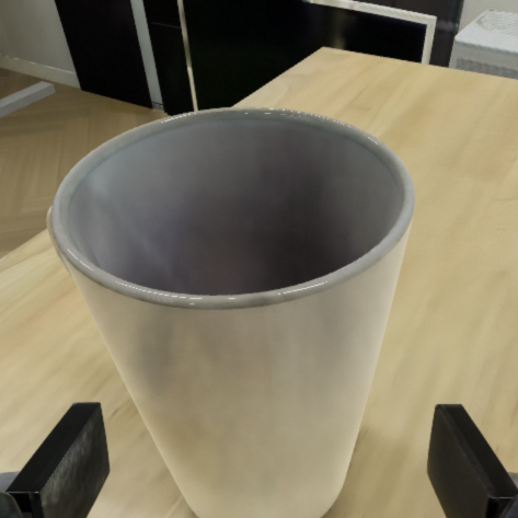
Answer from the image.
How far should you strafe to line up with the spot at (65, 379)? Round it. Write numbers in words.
left ten centimetres
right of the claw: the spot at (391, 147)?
yes
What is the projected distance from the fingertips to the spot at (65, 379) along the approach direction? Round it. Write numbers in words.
nine centimetres
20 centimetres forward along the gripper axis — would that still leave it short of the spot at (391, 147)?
yes
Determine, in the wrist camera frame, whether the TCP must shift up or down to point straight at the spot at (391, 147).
up
